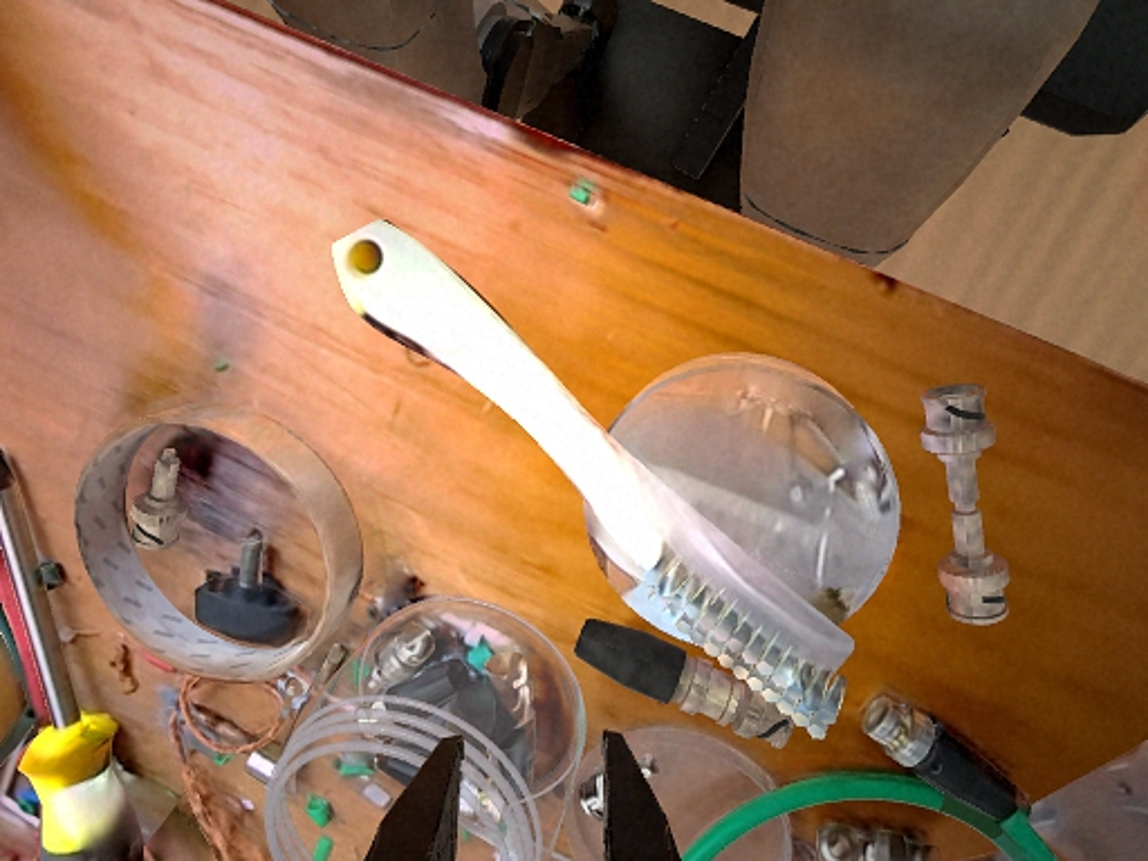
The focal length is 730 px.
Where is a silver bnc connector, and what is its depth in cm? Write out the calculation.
Position in the image: (153, 521)
Edge pixels: (159, 457), (159, 549)
Apparent size = 549 − 457 = 92 px
Actual size ≈ 2.8 cm
Depth = focal length × actual size ÷ apparent size = 730 × 2.8 ÷ 92 = 22.2 cm
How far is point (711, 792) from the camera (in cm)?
21.1
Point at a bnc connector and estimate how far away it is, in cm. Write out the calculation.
Position in the image: (610, 655)
Edge pixels: (677, 703), (696, 657)
Apparent size = √((696 − 677)² + (703 − 657)²) = 50 px
Actual size ≈ 1.3 cm
Depth = focal length × actual size ÷ apparent size = 730 × 1.3 ÷ 50 = 19.0 cm
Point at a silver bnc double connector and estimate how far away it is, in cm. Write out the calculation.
Position in the image: (967, 575)
Edge pixels: (951, 383), (981, 625)
Apparent size = √((981 − 951)² + (625 − 383)²) = 244 px
Actual size ≈ 5.6 cm
Depth = focal length × actual size ÷ apparent size = 730 × 5.6 ÷ 244 = 16.8 cm
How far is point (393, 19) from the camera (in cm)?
33.1
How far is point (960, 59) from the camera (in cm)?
21.5
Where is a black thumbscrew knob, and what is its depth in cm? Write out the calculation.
Position in the image: (274, 619)
Edge pixels: (227, 578), (295, 643)
Apparent size = √((295 − 227)² + (643 − 578)²) = 94 px
Actual size ≈ 3.0 cm
Depth = focal length × actual size ÷ apparent size = 730 × 3.0 ÷ 94 = 23.3 cm
